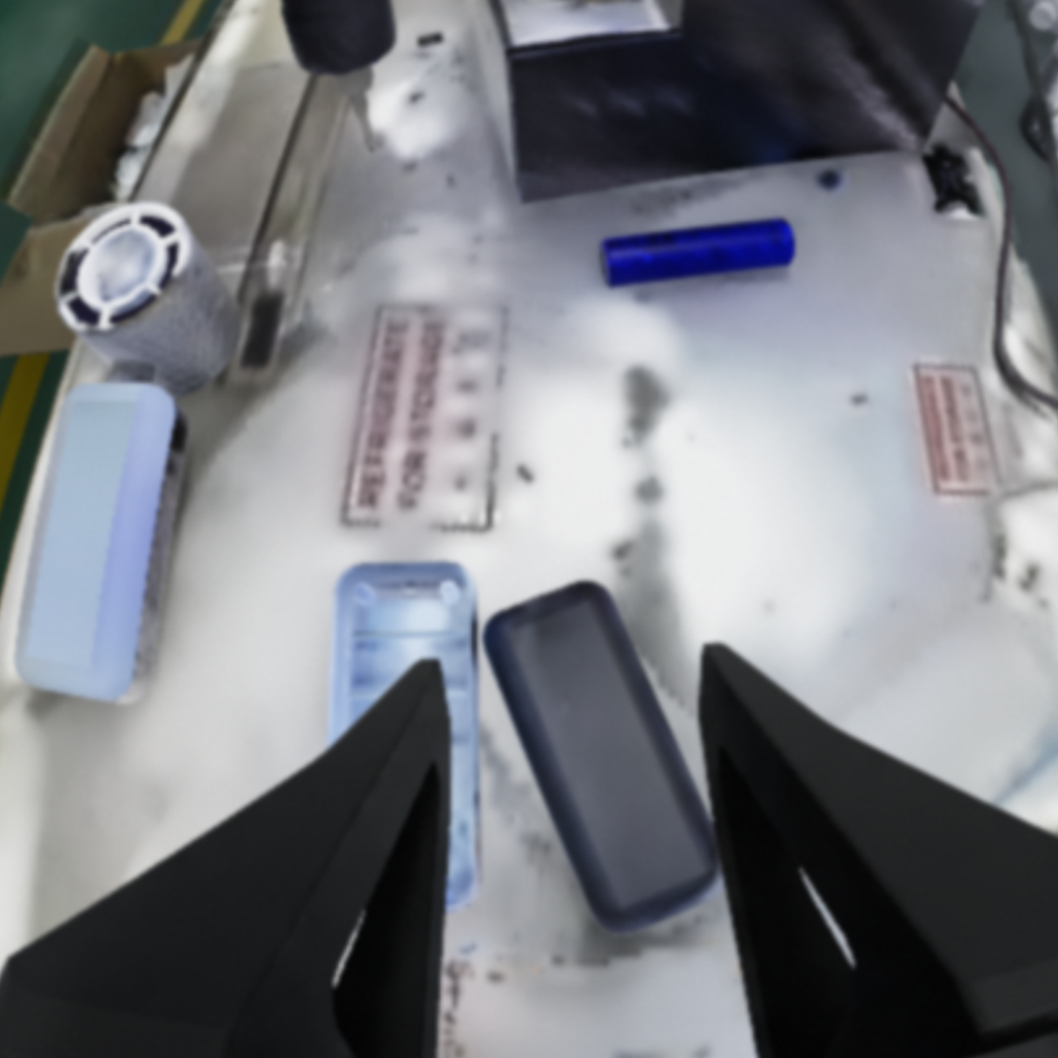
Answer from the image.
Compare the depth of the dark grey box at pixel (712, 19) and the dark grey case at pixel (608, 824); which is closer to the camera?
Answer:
the dark grey case
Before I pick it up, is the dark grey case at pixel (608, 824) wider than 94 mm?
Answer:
no
